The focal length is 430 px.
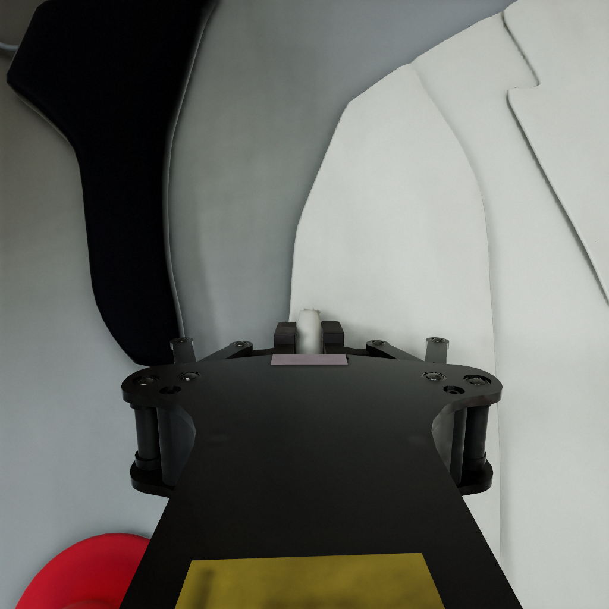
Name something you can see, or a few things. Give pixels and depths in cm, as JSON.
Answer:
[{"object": "black clothes hanger", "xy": [121, 138], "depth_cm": 19.8}]

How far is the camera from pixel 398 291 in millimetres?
178

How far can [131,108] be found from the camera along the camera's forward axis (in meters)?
0.20

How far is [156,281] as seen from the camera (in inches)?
7.01

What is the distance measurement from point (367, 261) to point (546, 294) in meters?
0.08

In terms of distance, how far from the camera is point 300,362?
115 mm

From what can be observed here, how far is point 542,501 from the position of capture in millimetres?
162

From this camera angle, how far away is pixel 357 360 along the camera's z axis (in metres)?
0.12

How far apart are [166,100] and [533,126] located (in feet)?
0.58

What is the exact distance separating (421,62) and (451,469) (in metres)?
0.21

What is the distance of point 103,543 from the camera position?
156 mm

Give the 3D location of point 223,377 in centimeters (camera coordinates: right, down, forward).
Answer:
(-2.0, 1.8, 10.5)

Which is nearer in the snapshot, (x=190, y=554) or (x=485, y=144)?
(x=190, y=554)

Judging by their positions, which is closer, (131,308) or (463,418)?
(463,418)

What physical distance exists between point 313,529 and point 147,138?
7.57 inches

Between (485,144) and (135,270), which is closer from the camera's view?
(135,270)

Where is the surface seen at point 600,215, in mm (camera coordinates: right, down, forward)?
(133, -40, 194)

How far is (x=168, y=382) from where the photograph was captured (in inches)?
4.02
